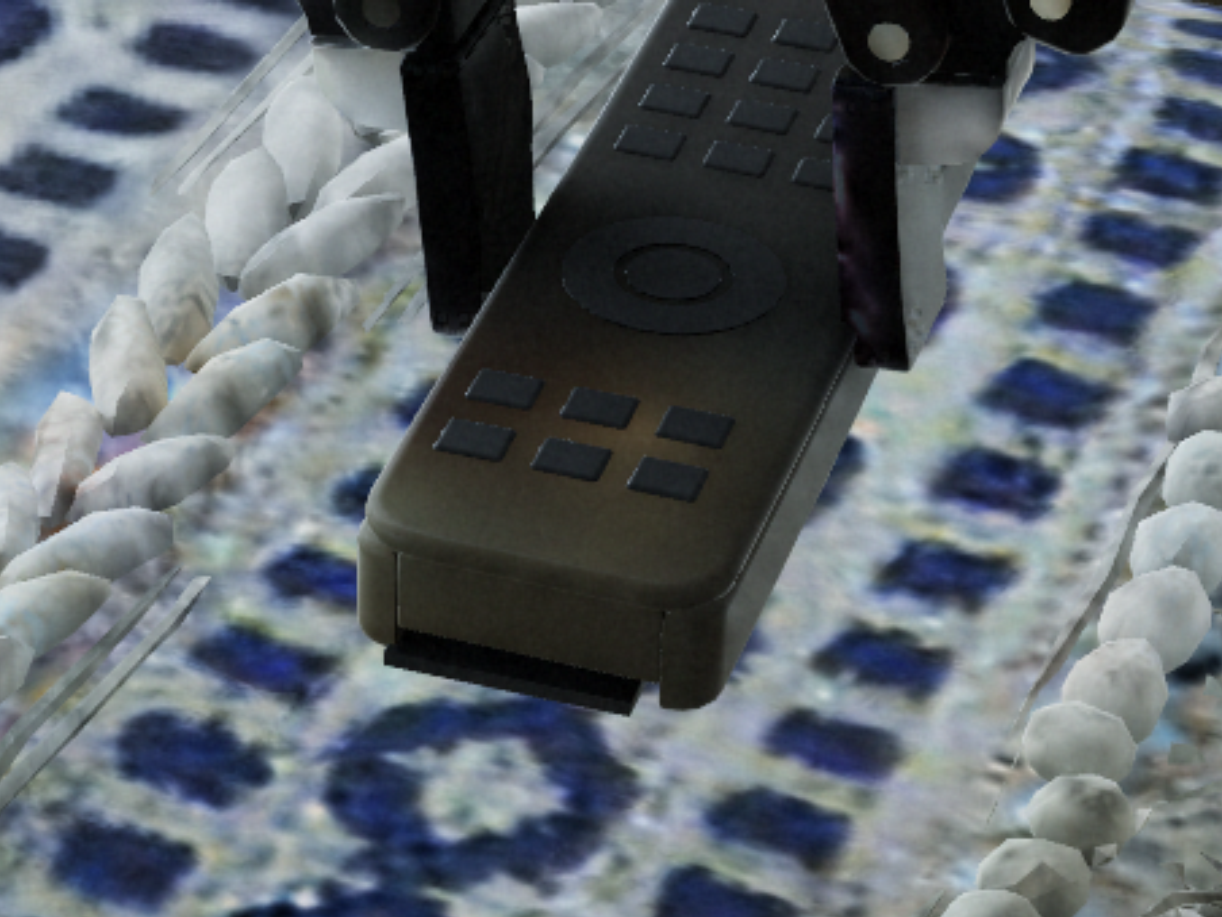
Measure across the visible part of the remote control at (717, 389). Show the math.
True size ≈ 4.4 cm
Edge pixels: (497, 280), (840, 451)
Size in pixels = √((840 - 497)² + (451 - 280)²) = 383 px
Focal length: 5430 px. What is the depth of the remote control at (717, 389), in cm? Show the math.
Distance from the camera = focal length × true size / size in pixels = 5430 × 4.4 / 383 = 62.4 cm
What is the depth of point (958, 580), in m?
0.73
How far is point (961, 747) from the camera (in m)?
0.70
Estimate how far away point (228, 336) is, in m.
0.75
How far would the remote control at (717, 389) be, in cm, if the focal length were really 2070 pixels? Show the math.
Distance from the camera = focal length × true size / size in pixels = 2070 × 4.4 / 383 = 23.8 cm
